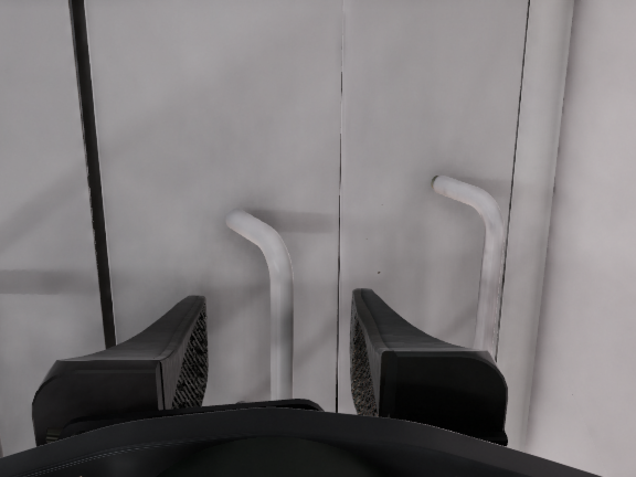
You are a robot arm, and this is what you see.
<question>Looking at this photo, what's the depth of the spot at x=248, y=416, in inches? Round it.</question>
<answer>5</answer>
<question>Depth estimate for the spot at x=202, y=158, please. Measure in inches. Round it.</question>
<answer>8</answer>
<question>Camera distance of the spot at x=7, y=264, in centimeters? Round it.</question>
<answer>19</answer>
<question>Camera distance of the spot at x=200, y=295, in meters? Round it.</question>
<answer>0.23</answer>
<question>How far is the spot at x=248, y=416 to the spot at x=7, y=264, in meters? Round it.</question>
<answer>0.09</answer>
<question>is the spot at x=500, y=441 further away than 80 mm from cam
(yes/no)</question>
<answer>yes</answer>
